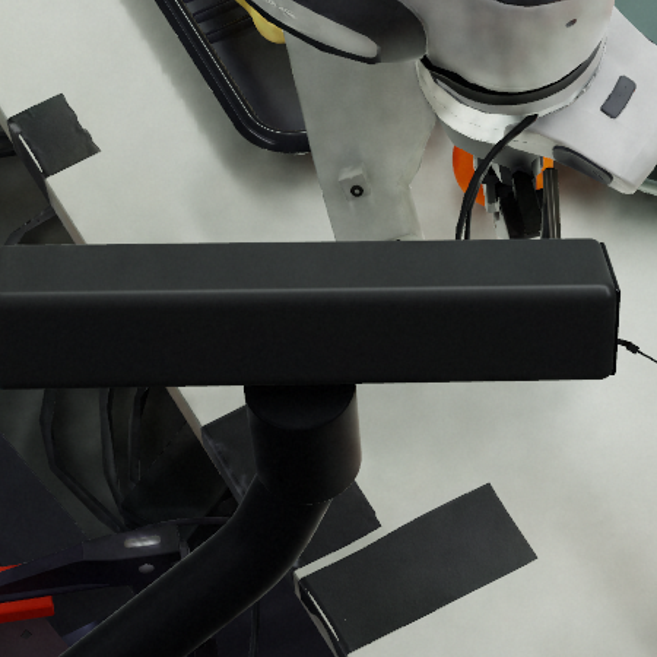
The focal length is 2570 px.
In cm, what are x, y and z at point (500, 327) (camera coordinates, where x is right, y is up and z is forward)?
(4.8, 0.0, 71.2)

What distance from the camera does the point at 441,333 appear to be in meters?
0.71

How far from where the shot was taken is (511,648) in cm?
124.3

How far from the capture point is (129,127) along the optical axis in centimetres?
143.8

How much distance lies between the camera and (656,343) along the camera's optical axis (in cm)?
133.6

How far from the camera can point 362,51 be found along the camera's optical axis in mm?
1118

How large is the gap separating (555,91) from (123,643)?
0.44 meters

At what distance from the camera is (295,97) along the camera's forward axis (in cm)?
144.1

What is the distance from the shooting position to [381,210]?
1.19 m

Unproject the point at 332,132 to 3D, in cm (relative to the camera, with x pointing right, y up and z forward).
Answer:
(0.2, 9.2, 120.4)

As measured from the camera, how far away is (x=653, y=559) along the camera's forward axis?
1265 millimetres

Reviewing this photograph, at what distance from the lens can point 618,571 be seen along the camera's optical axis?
4.142ft

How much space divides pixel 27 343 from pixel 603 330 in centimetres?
16.0

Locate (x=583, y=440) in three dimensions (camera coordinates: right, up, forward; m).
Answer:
(0.130, -0.057, 1.306)
